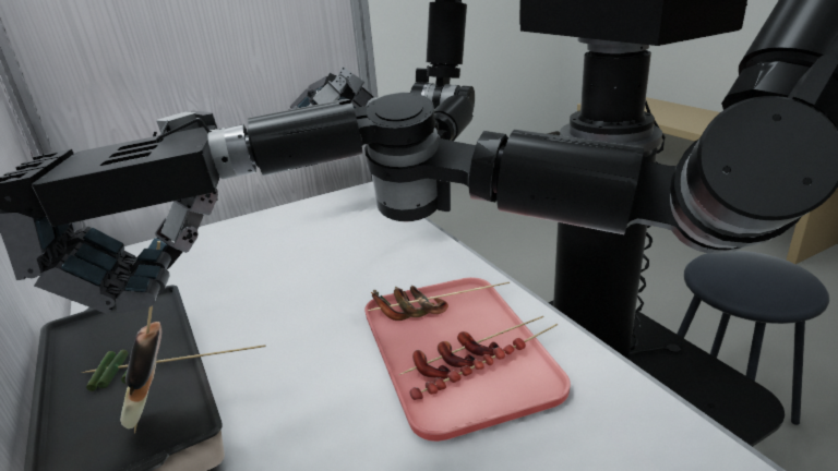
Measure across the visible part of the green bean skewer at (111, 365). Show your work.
True size ≈ 6.4 cm
Endpoints: (86, 386), (127, 353)
Size in pixels = sqrt((127 - 86)^2 + (386 - 353)^2) = 53 px
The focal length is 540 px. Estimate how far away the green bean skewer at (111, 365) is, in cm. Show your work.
Depth = focal length * true size / size in pixels = 540 * 6.4 / 53 = 65.2 cm
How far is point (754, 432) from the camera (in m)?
1.022
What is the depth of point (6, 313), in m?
0.693
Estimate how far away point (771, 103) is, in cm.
30.8
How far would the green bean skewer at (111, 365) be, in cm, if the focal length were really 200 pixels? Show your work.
Depth = focal length * true size / size in pixels = 200 * 6.4 / 53 = 24.2 cm
